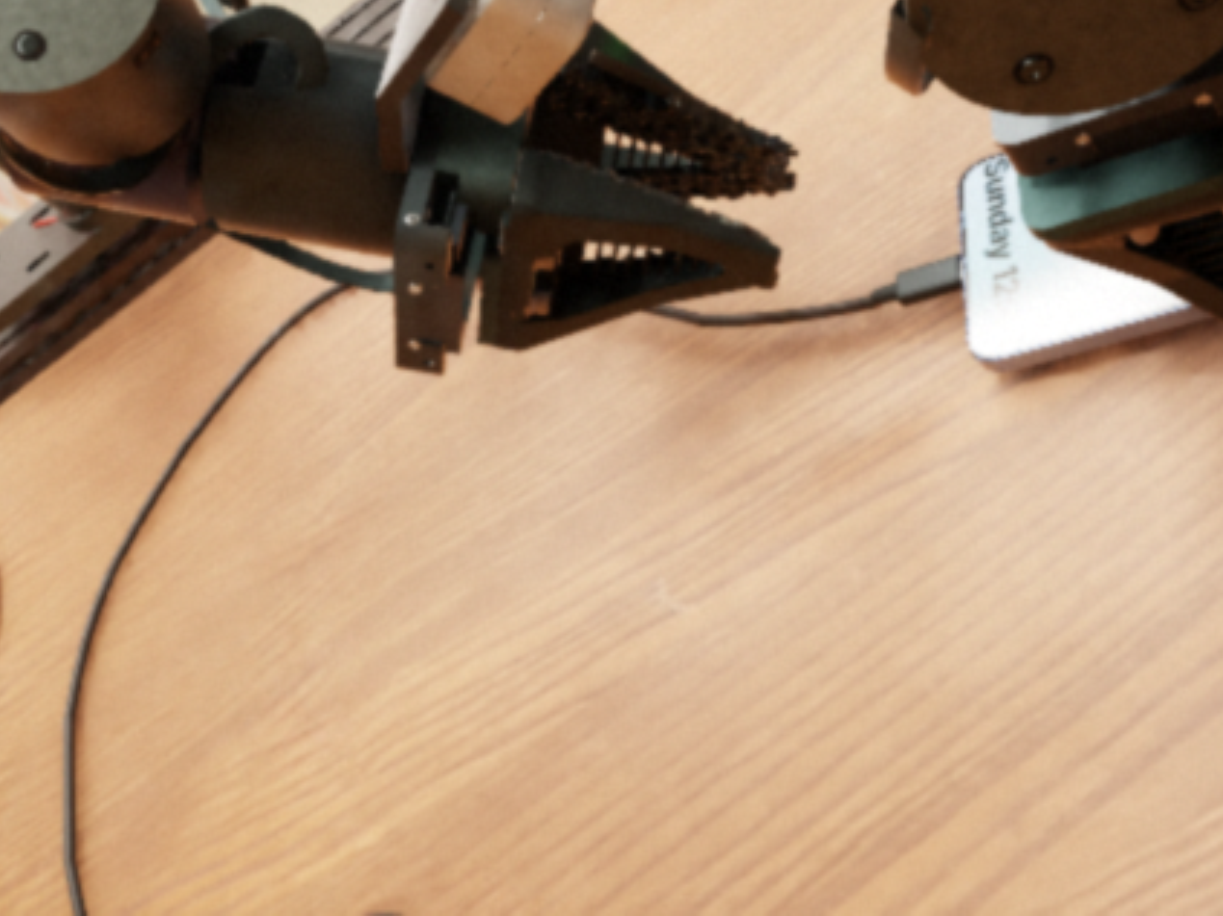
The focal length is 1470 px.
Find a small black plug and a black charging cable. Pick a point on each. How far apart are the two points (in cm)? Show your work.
Small black plug: pixel (917, 290), depth: about 44.7 cm
Black charging cable: pixel (73, 885), depth: about 54.1 cm
Gap in the image plane: about 36.4 cm
Depth gap = 54.1 - 44.7 = 9.4 cm
Total distance = sqrt(gap in the image plane^2 + depth gap^2) = sqrt(36.4^2 + 9.4^2) = 37.6 cm
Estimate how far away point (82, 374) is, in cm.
75.1
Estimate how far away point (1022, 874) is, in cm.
35.3
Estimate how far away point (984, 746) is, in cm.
37.5
